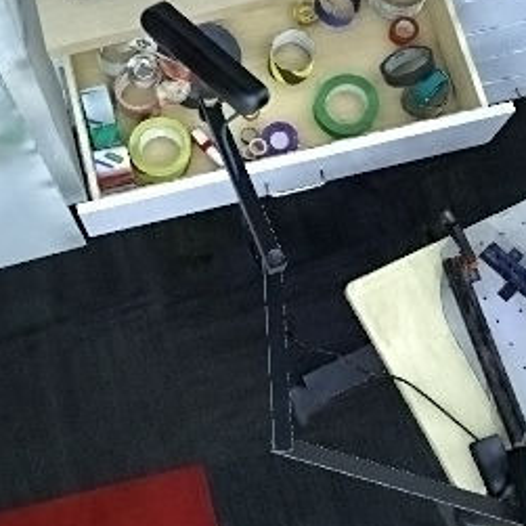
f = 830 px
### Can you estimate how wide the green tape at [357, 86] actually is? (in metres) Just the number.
0.12

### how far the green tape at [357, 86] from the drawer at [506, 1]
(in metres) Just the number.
0.40

